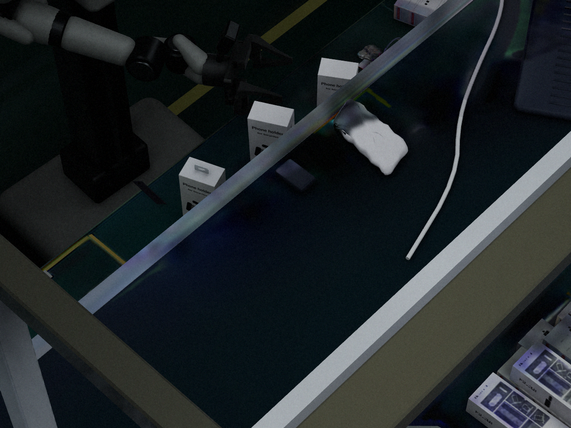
1. How much farther off is pixel 117,210 than the dark rectangular block at 285,171? Use m.
0.42 metres
2. How far away does the flat box at 538,378 sit from the point where this was shot? Use m.
2.07 metres
3. How far does the white cable at 419,236 lie from the point of view of this shot? Use m.
1.89 metres
4. Depth estimate for the white bag at 370,140, please. Use m.
1.98 metres
5. How far are the white cable at 419,236 and the white bag at 370,140 from each other? Use m.
0.18 metres
6. Can you tell how far pixel 453,60 is from the camera? Use m.
2.10 metres
